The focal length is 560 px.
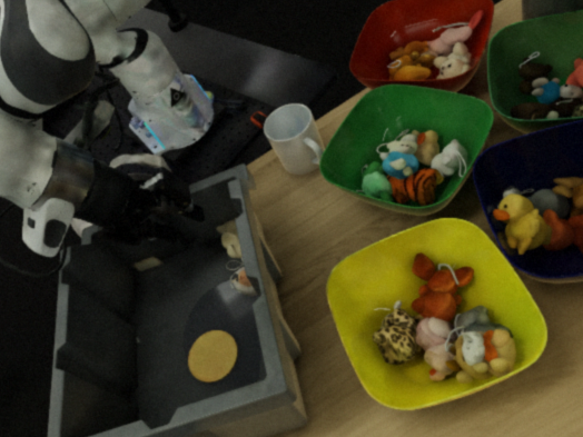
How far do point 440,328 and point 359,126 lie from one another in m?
0.33

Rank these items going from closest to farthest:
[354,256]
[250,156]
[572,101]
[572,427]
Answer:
[572,427], [354,256], [572,101], [250,156]

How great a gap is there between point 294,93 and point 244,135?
14.3cm

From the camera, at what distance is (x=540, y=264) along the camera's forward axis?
0.71m

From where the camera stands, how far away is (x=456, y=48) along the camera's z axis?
902mm

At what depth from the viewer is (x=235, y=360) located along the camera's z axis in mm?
749

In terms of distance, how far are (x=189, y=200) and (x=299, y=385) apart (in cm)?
26.8

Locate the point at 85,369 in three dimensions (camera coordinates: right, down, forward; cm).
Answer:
(-25.9, 18.9, 69.2)

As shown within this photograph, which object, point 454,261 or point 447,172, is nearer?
point 454,261

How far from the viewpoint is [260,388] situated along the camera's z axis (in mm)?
552

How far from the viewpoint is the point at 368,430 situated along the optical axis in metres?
0.67

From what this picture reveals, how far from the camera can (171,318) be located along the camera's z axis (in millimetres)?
822

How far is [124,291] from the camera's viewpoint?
840 millimetres

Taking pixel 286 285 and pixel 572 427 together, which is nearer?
pixel 572 427

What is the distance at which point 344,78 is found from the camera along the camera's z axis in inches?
91.63

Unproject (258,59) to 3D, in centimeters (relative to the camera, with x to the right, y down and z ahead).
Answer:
(-7.9, -37.5, 130.7)

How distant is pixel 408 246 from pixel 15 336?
6.185 ft
